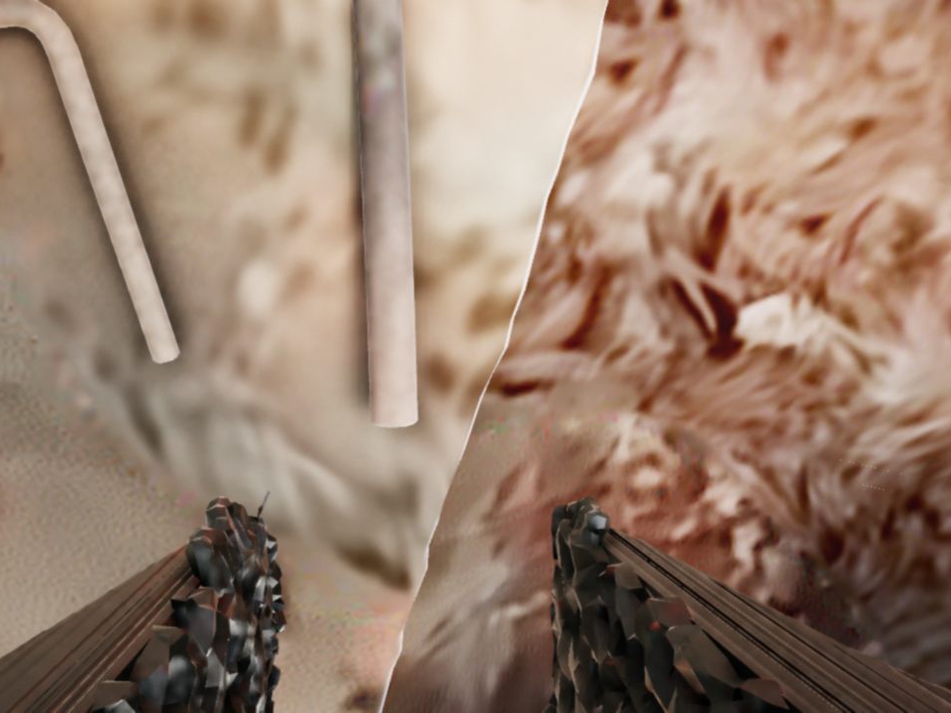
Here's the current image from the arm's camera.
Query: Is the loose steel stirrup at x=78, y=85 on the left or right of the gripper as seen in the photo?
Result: left
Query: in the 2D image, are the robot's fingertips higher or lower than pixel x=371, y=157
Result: lower
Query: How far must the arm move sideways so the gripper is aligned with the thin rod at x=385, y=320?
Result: left: 0.2 cm
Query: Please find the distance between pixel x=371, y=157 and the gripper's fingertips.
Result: 9.3 cm
